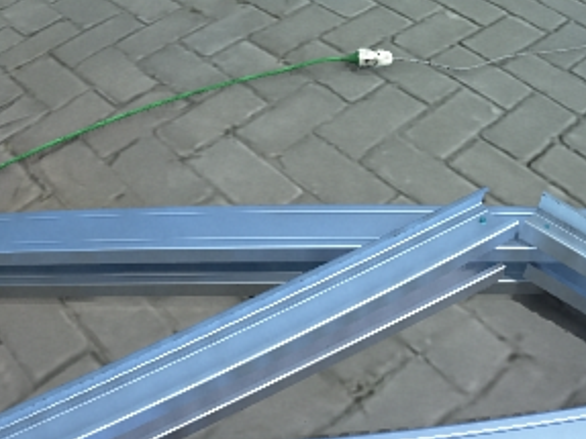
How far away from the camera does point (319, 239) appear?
2.834ft

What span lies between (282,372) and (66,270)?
1.254ft

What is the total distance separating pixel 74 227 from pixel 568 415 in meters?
0.693

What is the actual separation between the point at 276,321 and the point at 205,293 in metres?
0.186

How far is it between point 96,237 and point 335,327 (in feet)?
1.165

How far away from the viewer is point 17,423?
0.701m

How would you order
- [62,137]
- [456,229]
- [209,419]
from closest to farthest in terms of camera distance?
[209,419] < [456,229] < [62,137]

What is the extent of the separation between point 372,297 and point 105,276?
40.7 centimetres

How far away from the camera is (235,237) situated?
870 millimetres

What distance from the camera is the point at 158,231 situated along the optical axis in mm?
881

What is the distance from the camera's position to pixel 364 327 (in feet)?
2.821

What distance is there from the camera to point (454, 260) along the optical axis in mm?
802

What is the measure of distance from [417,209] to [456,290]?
0.407 feet

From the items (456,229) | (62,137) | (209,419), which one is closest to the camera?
(209,419)

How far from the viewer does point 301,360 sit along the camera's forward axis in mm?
831

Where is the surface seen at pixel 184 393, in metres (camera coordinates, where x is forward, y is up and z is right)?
(0.699, -0.190, -0.120)

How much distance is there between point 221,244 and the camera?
86.5cm

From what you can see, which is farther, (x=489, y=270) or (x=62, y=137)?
(x=62, y=137)

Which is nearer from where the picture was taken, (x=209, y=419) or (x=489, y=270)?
(x=209, y=419)

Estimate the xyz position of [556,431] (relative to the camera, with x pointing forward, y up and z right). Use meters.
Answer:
(0.680, -0.237, 0.302)

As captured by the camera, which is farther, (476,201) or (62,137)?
(62,137)

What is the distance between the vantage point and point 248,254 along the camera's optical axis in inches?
34.26

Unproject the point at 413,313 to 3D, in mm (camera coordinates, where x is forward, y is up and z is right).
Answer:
(834, -120, 156)
